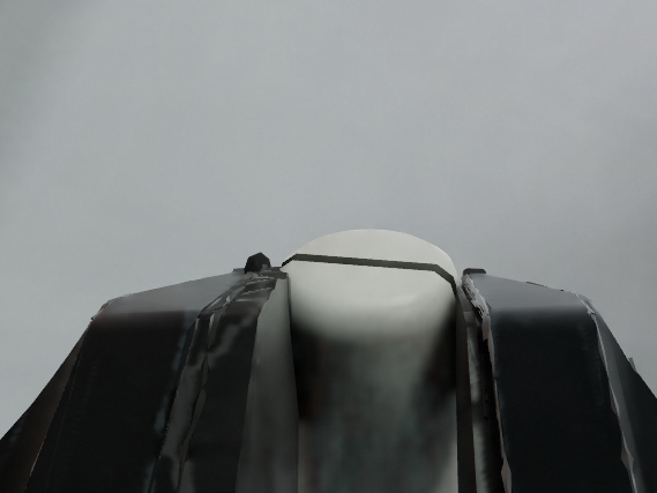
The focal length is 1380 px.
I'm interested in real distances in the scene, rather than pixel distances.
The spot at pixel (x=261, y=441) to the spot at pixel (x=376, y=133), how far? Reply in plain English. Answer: The distance of the spot at pixel (x=261, y=441) from the spot at pixel (x=376, y=133) is about 187 millimetres.
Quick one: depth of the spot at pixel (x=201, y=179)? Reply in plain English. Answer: The distance from the camera to the spot at pixel (x=201, y=179) comes out to 261 millimetres.
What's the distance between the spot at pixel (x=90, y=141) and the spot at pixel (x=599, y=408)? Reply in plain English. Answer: Going straight from the spot at pixel (x=90, y=141) to the spot at pixel (x=599, y=408) covers 212 millimetres.
